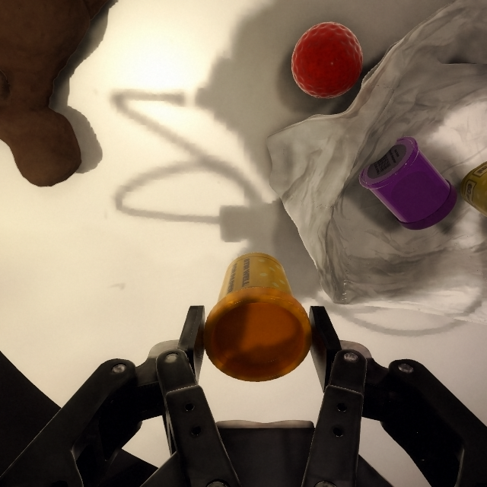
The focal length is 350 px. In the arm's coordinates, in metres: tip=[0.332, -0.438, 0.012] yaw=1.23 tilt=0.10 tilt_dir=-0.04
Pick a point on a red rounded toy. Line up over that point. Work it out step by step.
Red rounded toy: at (338, 55)
Where the gripper would land: (252, 283)
Offset right in the image ≈ 0.053 m
Offset up in the image ≈ 0.124 m
Image right, in the arm's axes = (cos(yaw), sin(yaw)) = (cos(1.23), sin(1.23)) = (0.334, 0.942)
Image up, in the arm's axes = (-sin(yaw), cos(yaw)) = (-0.942, 0.334)
Move = offset right × image right + offset up × image up = 0.053 × (0.334, 0.942) + 0.124 × (-0.942, 0.334) = (-0.099, 0.091) m
Target = tip + move = (0.332, -0.438) + (-0.099, 0.091) = (0.233, -0.347) m
Length of the move = √((-0.099)² + 0.091²) = 0.134 m
Lined up before the move (within 0.02 m)? 0.134 ≥ 0.02, so no
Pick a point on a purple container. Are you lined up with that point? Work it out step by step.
Purple container: at (402, 167)
Where the gripper would land: (252, 283)
Offset right in the image ≈ 0.103 m
Offset up in the image ≈ 0.057 m
Image right, in the arm's axes = (cos(yaw), sin(yaw)) = (cos(1.23), sin(1.23)) = (0.334, 0.942)
Image up, in the arm's axes = (-sin(yaw), cos(yaw)) = (-0.942, 0.334)
Move = offset right × image right + offset up × image up = 0.103 × (0.334, 0.942) + 0.057 × (-0.942, 0.334) = (-0.019, 0.116) m
Target = tip + move = (0.332, -0.438) + (-0.019, 0.116) = (0.313, -0.322) m
Length of the move = √((-0.019)² + 0.116²) = 0.118 m
Lined up (within 0.02 m)? 0.118 ≥ 0.02, so no
